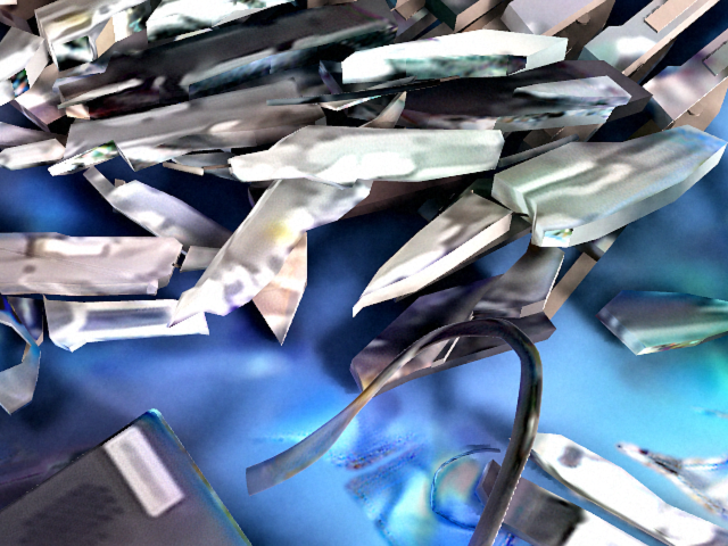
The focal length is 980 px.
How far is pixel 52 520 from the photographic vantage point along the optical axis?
10.68 inches

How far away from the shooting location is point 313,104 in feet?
1.114

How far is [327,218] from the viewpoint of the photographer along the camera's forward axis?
0.331 metres

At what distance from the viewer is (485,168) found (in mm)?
344

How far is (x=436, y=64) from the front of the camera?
1.133ft

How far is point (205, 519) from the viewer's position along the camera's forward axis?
275mm

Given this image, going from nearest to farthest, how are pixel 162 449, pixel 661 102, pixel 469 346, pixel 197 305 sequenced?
1. pixel 162 449
2. pixel 197 305
3. pixel 469 346
4. pixel 661 102

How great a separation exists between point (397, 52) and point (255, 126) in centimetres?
5.6

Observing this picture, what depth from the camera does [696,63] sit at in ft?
1.219

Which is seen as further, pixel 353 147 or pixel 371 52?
pixel 371 52

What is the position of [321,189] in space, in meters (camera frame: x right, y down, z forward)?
(-0.014, -0.028, 0.330)

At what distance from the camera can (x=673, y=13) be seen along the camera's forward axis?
377 mm

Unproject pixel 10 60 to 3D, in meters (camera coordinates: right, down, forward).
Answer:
(-0.124, -0.074, 0.342)

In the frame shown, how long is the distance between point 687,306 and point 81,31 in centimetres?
23.4

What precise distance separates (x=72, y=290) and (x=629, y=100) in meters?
0.208

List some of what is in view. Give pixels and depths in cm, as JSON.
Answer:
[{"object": "pale flat bar", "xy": [398, 149], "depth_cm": 32.9}]

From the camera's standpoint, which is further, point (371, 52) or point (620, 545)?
point (371, 52)

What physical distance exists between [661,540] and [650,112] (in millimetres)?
156
